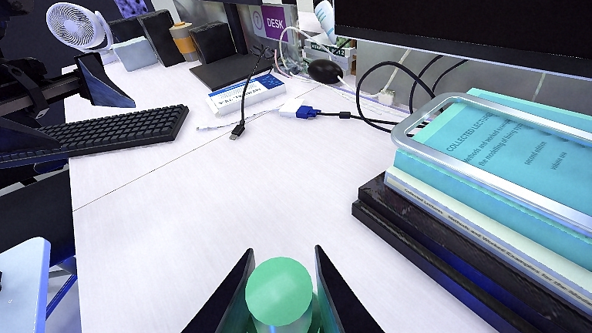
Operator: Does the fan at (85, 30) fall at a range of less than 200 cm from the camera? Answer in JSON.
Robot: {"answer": true}
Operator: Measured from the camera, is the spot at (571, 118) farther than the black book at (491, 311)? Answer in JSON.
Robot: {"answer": true}
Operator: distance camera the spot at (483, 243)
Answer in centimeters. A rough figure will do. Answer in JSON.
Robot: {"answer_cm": 22}
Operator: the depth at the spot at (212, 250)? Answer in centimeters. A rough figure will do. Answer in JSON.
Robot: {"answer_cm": 32}
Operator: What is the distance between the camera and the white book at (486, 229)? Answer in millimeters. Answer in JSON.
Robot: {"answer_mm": 216}
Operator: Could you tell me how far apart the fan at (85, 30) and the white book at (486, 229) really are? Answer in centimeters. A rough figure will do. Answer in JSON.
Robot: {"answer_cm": 152}
